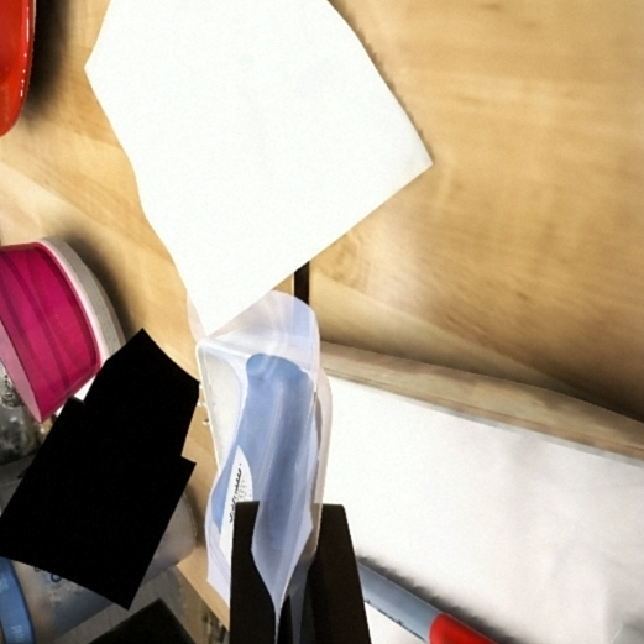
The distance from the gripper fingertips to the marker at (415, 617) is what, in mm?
166 mm, roughly.
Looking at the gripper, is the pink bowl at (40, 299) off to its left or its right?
Going by the photo, left.
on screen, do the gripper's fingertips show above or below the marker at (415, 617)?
The gripper's fingertips appear above the marker at (415, 617) in the photo.
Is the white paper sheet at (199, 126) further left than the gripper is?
yes
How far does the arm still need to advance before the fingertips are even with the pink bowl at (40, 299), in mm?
257 mm in the pointing direction.
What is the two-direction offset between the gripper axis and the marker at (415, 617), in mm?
The alignment correction needed for the marker at (415, 617) in the gripper frame is 56 mm to the right and 129 mm down.
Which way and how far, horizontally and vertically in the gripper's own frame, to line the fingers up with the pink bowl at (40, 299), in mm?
Move 121 mm to the left and 89 mm down.
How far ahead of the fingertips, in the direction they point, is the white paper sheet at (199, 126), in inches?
It's 8.1 in.
